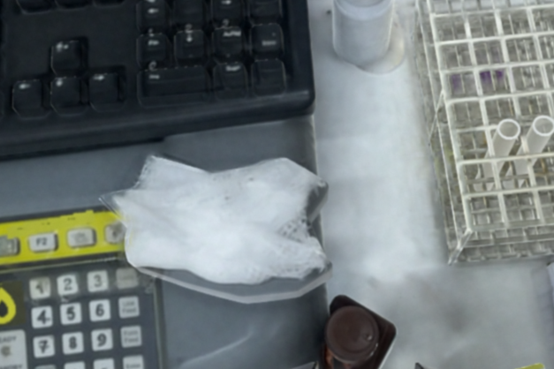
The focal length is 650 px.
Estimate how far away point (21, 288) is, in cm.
33.1
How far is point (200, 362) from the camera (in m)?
0.32
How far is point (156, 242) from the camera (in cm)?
29.6
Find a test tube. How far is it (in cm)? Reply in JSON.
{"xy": [539, 125], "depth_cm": 34.9}
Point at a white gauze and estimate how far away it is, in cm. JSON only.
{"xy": [262, 247], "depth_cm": 29.1}
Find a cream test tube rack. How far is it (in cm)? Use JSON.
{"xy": [491, 71], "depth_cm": 39.5}
